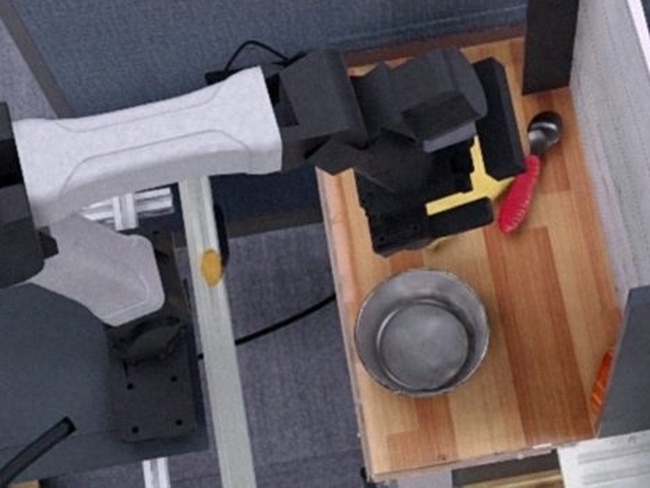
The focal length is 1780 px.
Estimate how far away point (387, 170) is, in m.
1.355
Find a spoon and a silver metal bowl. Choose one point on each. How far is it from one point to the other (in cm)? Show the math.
Spoon: at (511, 211), depth: about 166.4 cm
Silver metal bowl: at (427, 313), depth: about 164.5 cm
Gap across the image: about 12.2 cm
Depth gap = 166.4 - 164.5 = 1.9 cm
Total distance = sqrt(gap across the image^2 + depth gap^2) = sqrt(12.2^2 + 1.9^2) = 12.3 cm
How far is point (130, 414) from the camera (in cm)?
159.8
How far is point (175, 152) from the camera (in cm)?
123.8
